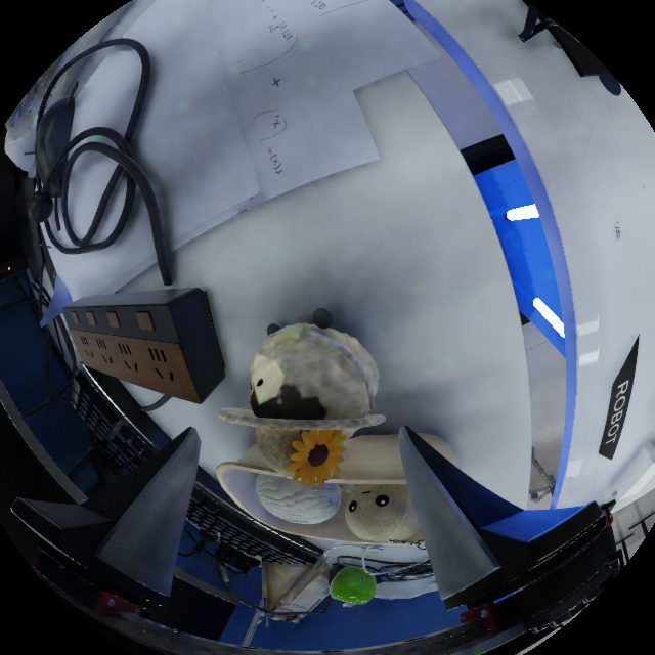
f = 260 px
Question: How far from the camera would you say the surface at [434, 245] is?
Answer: roughly 112mm

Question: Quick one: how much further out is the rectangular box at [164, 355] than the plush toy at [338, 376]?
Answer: roughly 40mm

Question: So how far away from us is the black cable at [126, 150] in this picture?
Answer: roughly 103mm

